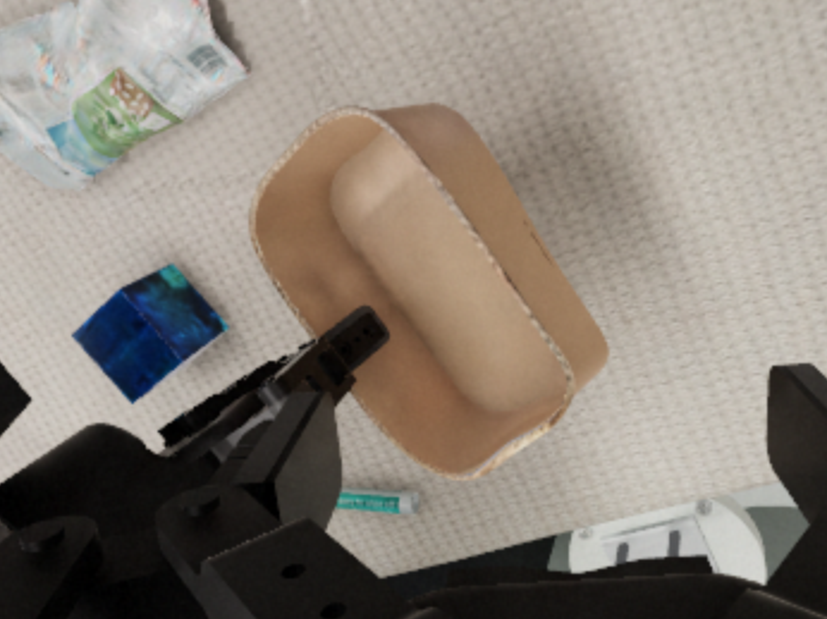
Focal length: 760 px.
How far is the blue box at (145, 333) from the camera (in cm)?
50.7
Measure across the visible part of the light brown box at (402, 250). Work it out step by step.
Actual size ≈ 16.7 cm
Edge pixels: (315, 119), (530, 441)
Apparent size = √((530 - 315)² + (441 - 119)²) = 387 px
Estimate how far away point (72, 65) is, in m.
0.47
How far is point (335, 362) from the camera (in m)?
0.33
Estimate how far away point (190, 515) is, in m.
0.10
